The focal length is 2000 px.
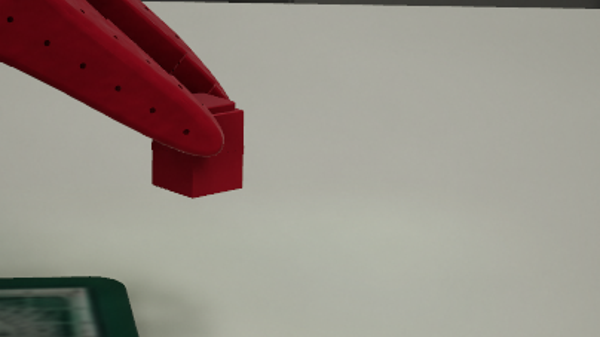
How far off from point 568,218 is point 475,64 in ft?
0.675

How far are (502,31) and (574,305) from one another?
1.151 ft

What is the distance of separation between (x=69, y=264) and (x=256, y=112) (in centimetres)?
18.3

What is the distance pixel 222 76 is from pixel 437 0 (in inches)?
56.58

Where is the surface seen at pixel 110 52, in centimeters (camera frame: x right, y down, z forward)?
(-4.2, -2.6, 44.4)

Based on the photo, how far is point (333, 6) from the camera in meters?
0.903

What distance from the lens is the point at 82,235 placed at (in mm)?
567

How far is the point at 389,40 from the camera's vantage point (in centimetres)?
84.0

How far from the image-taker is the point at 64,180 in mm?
618

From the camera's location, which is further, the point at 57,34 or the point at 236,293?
the point at 236,293

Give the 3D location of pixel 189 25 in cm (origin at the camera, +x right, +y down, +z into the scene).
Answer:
(-4.7, -6.0, 84.7)

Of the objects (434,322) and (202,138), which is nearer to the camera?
(202,138)

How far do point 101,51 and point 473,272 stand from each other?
154 millimetres

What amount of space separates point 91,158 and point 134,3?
0.165 metres

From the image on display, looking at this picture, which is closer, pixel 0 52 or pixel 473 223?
pixel 0 52

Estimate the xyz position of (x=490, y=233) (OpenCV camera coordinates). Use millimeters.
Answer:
(56, 19, 589)

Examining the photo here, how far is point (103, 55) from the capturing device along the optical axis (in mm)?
443

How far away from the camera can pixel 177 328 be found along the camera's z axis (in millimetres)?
499

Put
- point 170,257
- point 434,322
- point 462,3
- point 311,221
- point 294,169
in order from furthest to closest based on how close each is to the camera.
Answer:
point 462,3, point 294,169, point 311,221, point 170,257, point 434,322

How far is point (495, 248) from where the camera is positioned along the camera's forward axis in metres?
0.576

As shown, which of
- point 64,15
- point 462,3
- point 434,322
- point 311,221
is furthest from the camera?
point 462,3

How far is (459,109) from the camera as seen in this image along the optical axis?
73.2 cm

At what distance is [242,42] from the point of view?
0.822 m
